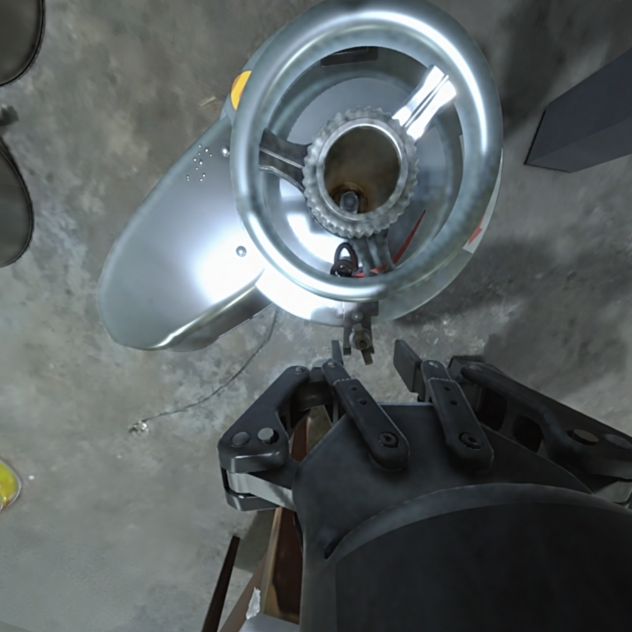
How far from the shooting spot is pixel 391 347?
65.2cm

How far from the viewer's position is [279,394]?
97mm

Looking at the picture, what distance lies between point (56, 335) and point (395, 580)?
105.3 centimetres

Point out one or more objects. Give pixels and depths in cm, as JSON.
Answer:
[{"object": "metal grinder", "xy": [295, 102], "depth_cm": 15.1}]

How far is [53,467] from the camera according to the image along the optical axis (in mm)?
846

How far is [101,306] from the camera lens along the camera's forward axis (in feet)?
0.655

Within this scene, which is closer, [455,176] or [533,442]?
[533,442]

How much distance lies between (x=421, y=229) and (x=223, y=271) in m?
0.164

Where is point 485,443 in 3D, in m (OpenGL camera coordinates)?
(0.051, -0.038, -0.066)

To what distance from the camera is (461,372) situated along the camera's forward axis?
0.377 ft

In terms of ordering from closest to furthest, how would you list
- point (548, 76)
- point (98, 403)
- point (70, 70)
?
point (548, 76), point (70, 70), point (98, 403)

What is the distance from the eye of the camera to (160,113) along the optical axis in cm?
51.5

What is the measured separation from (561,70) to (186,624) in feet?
8.161

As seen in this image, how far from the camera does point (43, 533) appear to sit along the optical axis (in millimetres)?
959

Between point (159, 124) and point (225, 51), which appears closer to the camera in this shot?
point (225, 51)

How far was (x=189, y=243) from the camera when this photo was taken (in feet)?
0.587

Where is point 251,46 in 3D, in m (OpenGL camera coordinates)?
(-0.138, 0.583, -0.474)

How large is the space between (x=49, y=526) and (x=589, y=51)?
2.302 meters
